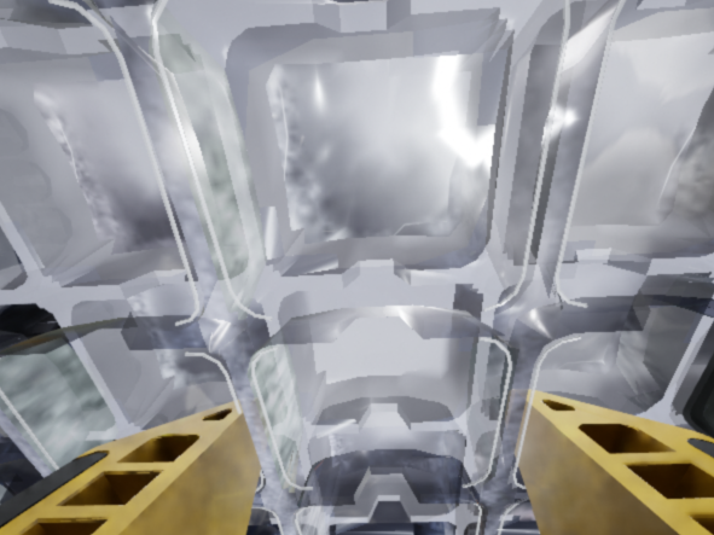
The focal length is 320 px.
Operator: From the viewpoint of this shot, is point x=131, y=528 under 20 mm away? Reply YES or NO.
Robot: NO.
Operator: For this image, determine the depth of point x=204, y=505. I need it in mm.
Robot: About 59 mm.
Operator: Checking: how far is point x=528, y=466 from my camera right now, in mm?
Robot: About 72 mm.
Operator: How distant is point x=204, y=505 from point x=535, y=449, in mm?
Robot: About 74 mm.
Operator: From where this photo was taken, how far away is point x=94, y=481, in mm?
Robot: About 54 mm.
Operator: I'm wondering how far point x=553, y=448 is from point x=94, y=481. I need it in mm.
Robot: About 88 mm.
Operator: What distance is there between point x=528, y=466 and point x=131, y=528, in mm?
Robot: About 82 mm.
